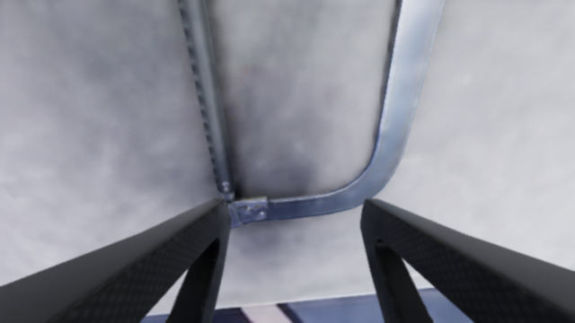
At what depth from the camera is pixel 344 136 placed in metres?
0.12

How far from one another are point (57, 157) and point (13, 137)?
0.84 inches

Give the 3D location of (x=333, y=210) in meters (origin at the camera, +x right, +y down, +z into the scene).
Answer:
(0.028, 0.030, 0.136)

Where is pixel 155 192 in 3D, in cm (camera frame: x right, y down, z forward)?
(-8.0, 1.9, 13.4)

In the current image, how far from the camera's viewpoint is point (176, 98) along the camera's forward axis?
0.11 m

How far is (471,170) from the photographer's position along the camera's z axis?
127mm

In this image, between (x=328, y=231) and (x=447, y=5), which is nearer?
(x=447, y=5)

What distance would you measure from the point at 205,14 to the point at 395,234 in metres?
0.10

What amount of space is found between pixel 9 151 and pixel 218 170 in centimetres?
11.5

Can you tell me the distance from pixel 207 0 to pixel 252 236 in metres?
0.13

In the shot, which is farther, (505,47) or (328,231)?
(328,231)

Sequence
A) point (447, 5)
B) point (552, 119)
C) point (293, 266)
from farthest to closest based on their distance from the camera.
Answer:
point (293, 266) → point (552, 119) → point (447, 5)

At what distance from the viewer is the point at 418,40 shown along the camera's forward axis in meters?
0.09

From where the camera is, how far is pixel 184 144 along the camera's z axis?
0.390 feet

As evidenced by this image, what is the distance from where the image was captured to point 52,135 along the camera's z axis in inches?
4.55

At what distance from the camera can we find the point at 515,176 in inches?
5.09

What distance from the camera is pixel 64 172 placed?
0.415 feet

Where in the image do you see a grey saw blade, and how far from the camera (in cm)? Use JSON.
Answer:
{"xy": [208, 87], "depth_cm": 9.6}
